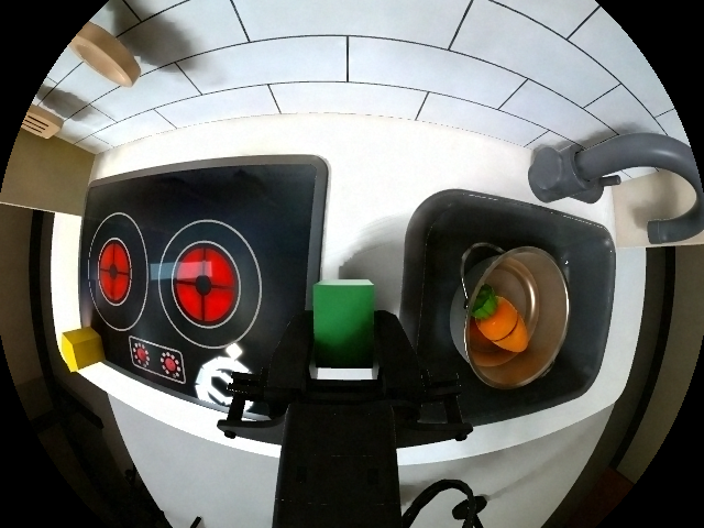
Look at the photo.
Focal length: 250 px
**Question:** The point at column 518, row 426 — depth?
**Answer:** 0.155m

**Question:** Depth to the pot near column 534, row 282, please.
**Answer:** 0.206m

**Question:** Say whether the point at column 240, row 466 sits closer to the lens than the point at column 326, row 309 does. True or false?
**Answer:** false

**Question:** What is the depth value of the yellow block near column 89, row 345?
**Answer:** 0.130m

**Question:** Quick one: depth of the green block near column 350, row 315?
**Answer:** 0.103m

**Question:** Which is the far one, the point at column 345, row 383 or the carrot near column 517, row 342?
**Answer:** the carrot near column 517, row 342

